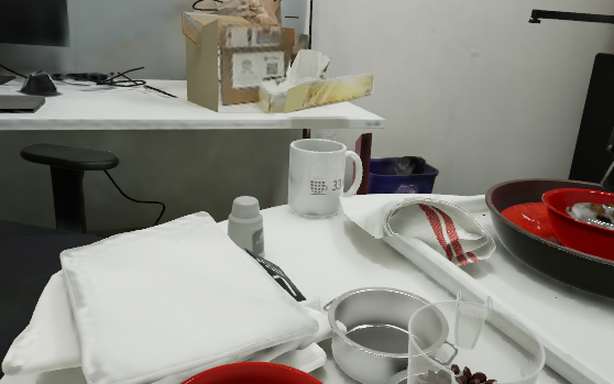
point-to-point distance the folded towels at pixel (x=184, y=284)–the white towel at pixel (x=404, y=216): 29 cm
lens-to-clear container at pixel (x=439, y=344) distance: 35 cm
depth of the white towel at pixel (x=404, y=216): 58 cm
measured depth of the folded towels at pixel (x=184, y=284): 38 cm
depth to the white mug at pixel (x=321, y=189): 68 cm
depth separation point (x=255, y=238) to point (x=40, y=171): 141 cm
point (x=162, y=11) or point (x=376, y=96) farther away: point (x=376, y=96)
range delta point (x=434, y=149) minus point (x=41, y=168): 48 cm
